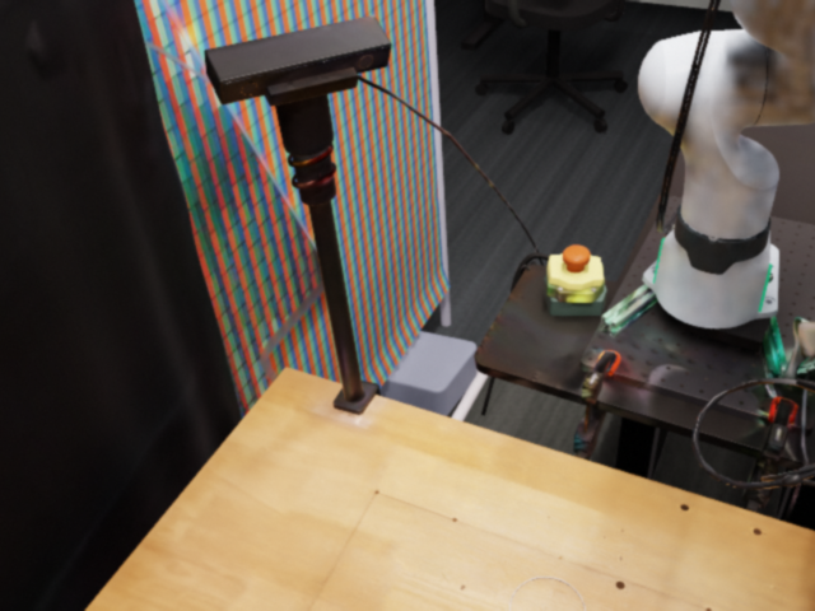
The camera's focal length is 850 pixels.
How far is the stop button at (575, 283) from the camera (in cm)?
125.1
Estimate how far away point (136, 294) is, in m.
1.089
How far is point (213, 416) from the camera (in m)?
1.365
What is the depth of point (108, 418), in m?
1.041
